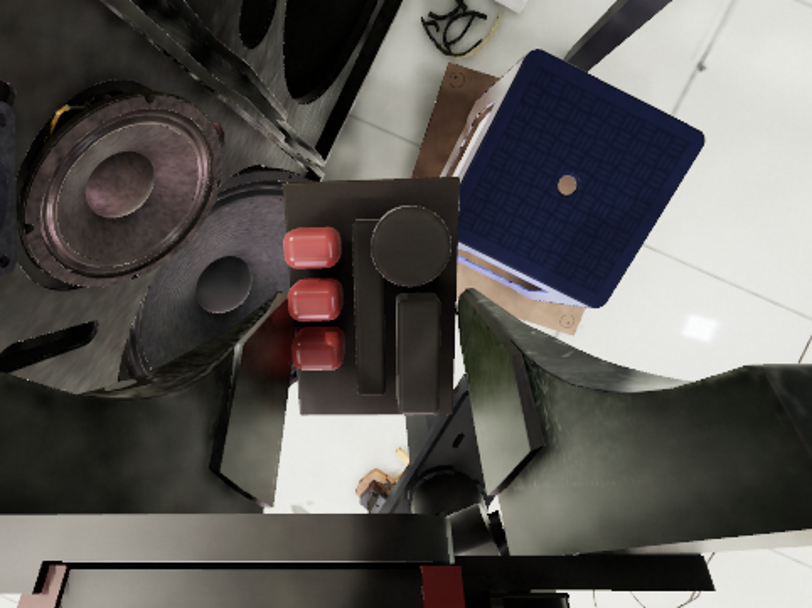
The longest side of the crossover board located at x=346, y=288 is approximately 8.4 centimetres.
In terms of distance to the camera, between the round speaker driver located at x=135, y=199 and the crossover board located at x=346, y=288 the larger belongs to the round speaker driver.
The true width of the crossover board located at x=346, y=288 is 5.8 centimetres.
